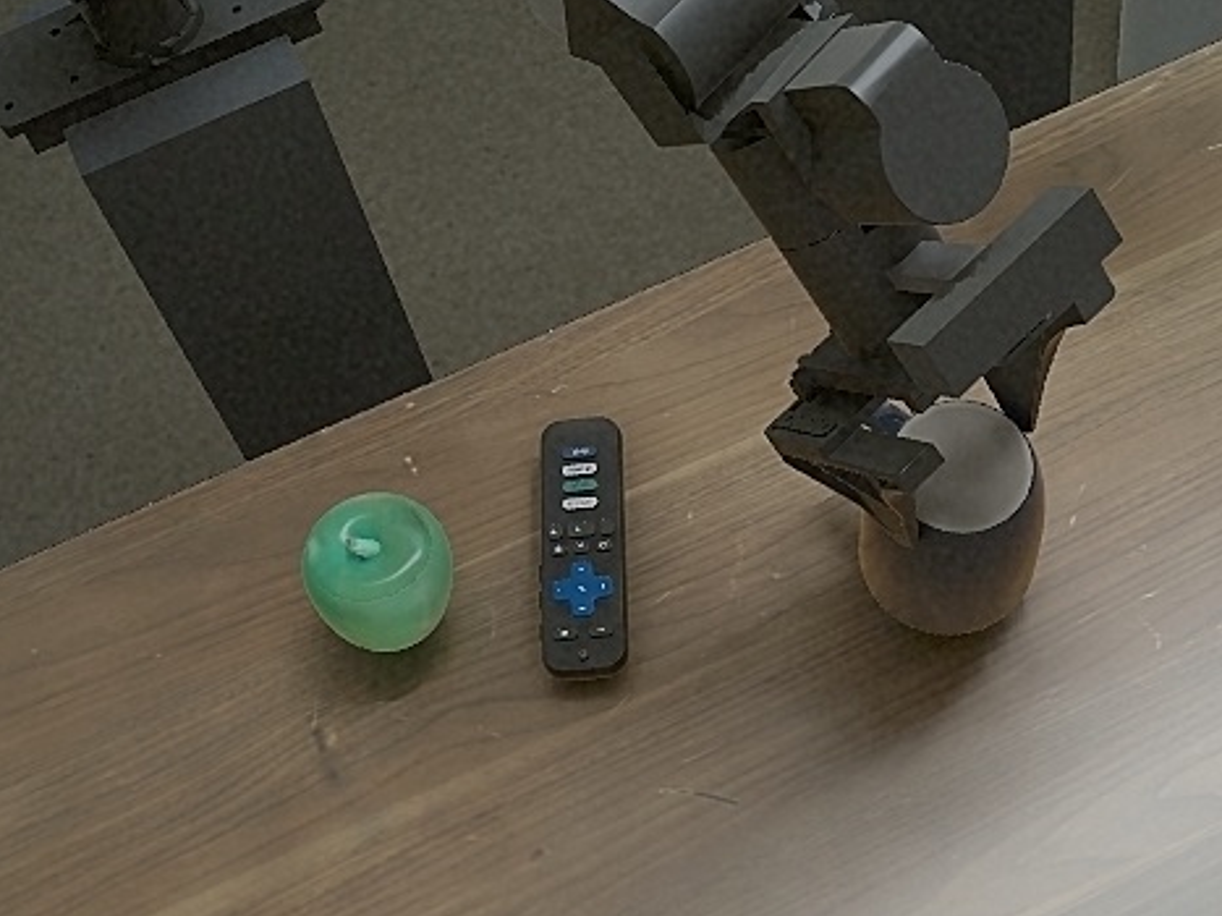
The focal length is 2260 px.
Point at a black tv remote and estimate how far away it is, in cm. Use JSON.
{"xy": [597, 501], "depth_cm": 110.4}
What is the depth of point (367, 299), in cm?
147.1
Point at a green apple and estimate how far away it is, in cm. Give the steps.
Pixel: (393, 550)
Edge pixels: (376, 492), (376, 651)
Size in pixels = 651 - 492 = 159 px
Physical size: about 7.6 cm
Distance from the camera = focal length * physical size / size in pixels = 2260 * 7.6 / 159 = 108.0 cm
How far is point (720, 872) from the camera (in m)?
1.026
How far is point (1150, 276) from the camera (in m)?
1.152
